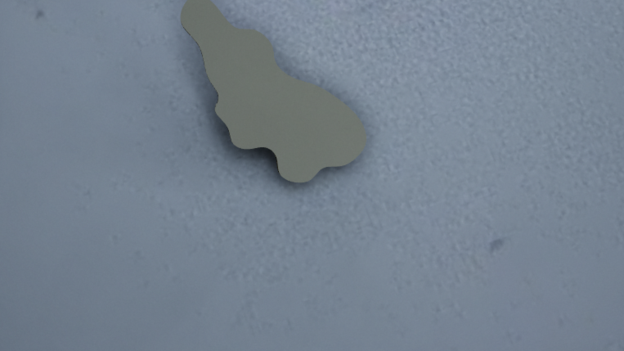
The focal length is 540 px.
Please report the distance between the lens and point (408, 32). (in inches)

I'd estimate 8.7 inches.

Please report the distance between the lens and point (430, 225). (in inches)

I'd estimate 8.1 inches.

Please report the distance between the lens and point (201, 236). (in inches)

I'd estimate 7.8 inches.

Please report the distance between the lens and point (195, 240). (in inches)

I'd estimate 7.8 inches.

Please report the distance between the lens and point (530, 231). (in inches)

I'd estimate 8.1 inches.

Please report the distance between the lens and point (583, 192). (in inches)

I'd estimate 8.3 inches.

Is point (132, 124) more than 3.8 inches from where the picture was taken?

yes

